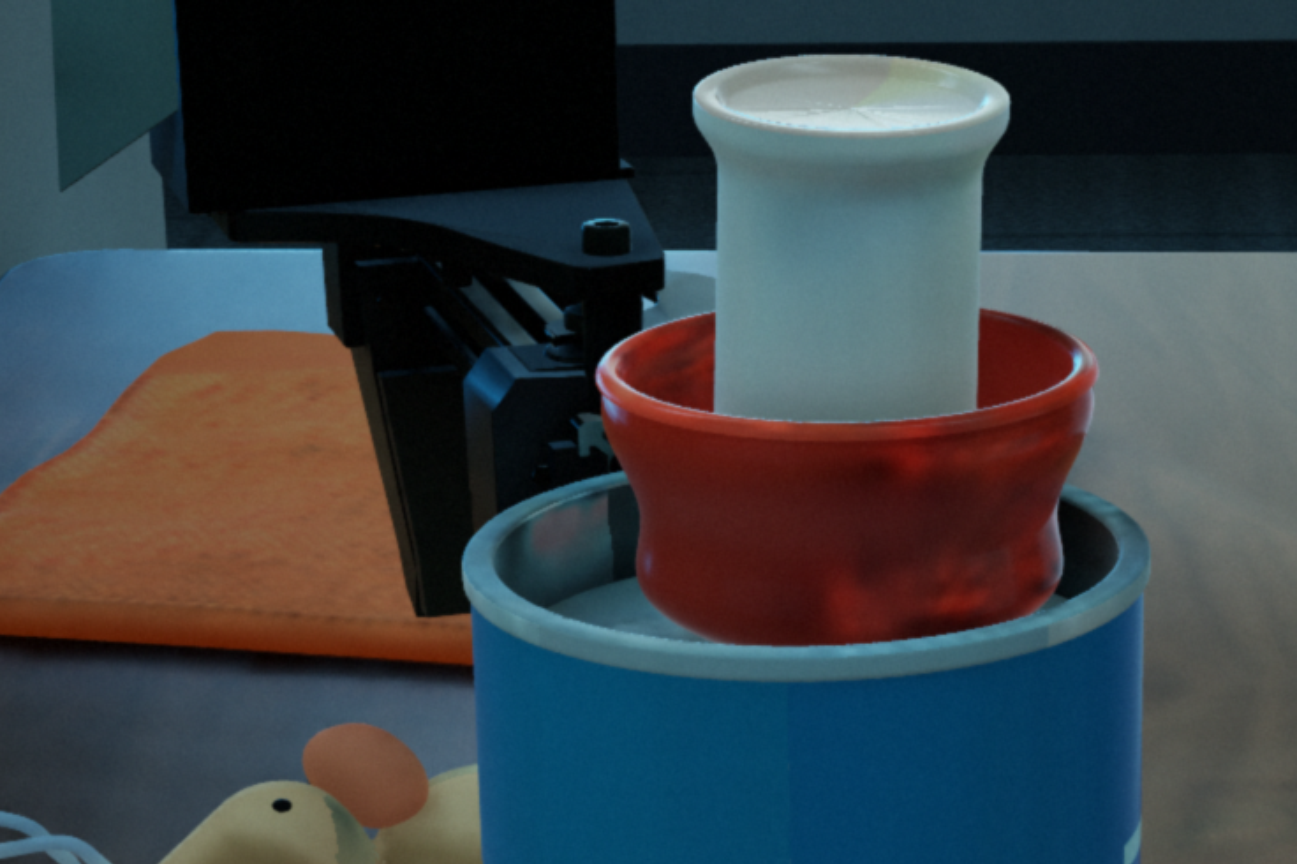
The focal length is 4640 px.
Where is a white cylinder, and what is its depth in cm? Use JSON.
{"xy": [822, 198], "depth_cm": 42.0}
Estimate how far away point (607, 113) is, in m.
0.508
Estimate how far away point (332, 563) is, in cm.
67.7
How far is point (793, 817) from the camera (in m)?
0.417
